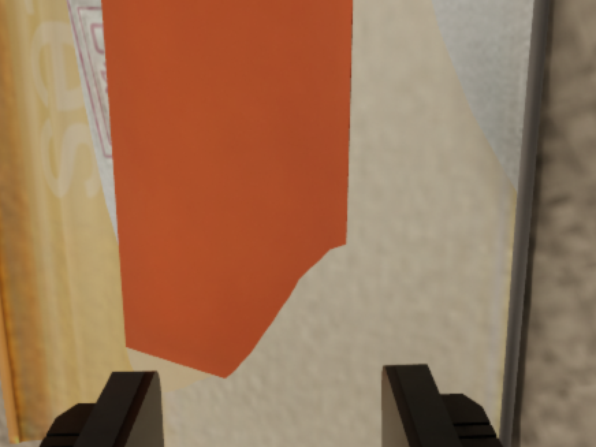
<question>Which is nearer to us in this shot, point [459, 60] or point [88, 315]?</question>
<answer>Point [459, 60]</answer>
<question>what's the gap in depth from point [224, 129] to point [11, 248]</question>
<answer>4 cm</answer>
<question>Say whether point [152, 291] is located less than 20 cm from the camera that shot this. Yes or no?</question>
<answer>No</answer>
